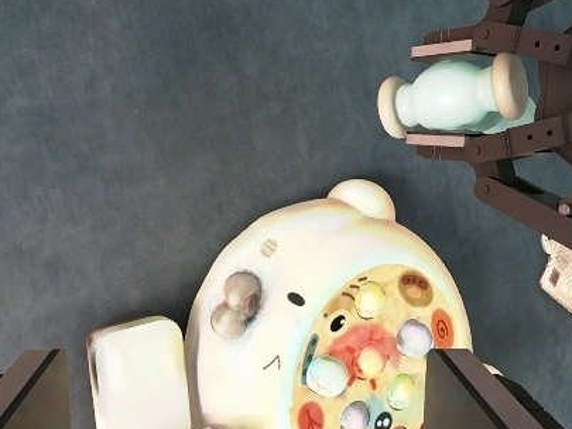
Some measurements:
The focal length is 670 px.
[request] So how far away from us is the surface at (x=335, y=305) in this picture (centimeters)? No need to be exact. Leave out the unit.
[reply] 40
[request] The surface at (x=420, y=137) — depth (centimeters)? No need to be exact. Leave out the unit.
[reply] 35
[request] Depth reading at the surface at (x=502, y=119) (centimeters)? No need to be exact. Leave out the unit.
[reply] 39
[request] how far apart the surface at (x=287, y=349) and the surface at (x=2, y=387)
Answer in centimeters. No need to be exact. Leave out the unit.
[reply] 28
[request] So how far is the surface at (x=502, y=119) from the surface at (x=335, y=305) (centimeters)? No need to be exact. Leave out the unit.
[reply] 14
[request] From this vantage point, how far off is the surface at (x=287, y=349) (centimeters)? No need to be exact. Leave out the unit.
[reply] 38
